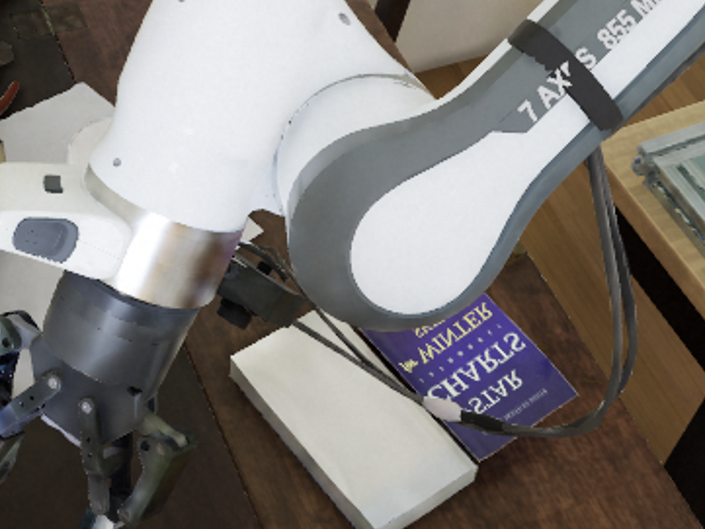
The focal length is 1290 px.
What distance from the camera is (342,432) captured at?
1.017 meters

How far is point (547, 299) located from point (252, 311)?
0.496 m

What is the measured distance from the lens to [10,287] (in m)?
1.102

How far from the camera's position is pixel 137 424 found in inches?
27.17

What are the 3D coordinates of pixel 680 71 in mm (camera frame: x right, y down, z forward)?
(149, -88, 609)

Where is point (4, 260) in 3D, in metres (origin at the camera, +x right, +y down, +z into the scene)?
(-0.307, -0.004, 1.120)

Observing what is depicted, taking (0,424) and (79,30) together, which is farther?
(79,30)

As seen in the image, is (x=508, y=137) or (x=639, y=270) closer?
(x=508, y=137)

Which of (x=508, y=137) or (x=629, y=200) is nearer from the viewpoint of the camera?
(x=508, y=137)

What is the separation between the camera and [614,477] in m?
1.059

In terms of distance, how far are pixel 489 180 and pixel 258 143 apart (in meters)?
0.123

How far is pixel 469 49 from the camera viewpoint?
2484 mm

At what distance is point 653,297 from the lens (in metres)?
1.370

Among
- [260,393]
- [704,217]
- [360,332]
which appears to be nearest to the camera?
[260,393]

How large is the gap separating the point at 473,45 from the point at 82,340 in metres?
1.908

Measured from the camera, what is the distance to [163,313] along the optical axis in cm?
66.2

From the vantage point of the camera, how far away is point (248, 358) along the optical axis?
1051 mm

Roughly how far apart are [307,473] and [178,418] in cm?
11.5

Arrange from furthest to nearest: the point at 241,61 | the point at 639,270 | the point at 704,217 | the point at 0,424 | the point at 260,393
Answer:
1. the point at 639,270
2. the point at 704,217
3. the point at 260,393
4. the point at 0,424
5. the point at 241,61

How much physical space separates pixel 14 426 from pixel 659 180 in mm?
788

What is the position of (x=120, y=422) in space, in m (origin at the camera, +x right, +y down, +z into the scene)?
(-0.127, 0.086, 0.692)

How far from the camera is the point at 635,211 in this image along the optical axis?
1.324 meters

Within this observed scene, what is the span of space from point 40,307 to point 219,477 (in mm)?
226
